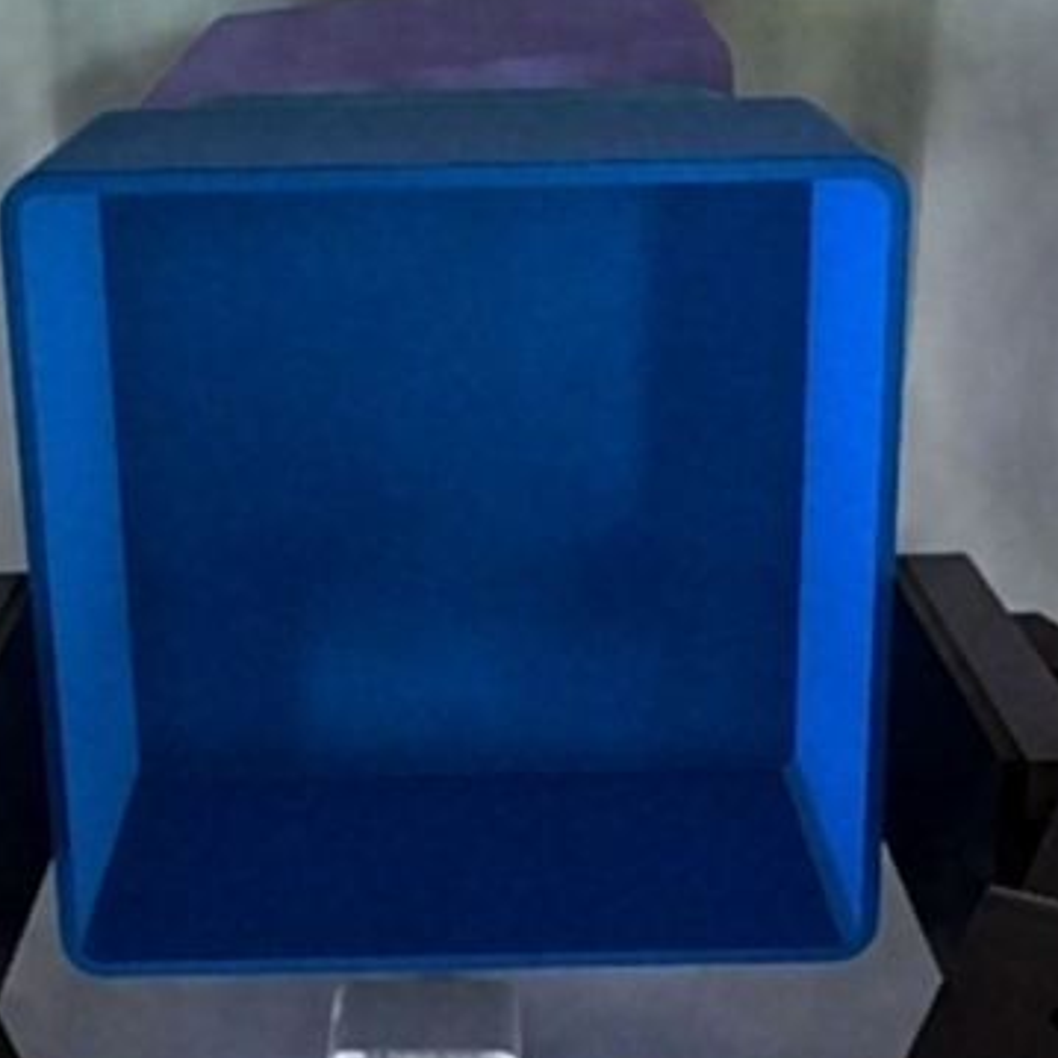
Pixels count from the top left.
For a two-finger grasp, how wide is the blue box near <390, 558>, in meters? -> 0.066 m
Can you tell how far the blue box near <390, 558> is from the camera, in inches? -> 6.9 in
